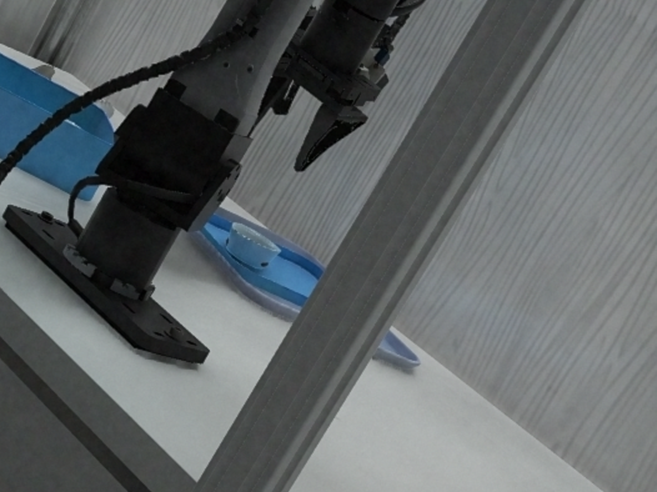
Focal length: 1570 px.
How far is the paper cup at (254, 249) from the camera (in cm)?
157.0
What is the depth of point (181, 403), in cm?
103.4
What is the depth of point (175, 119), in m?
1.126
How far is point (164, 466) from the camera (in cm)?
93.0
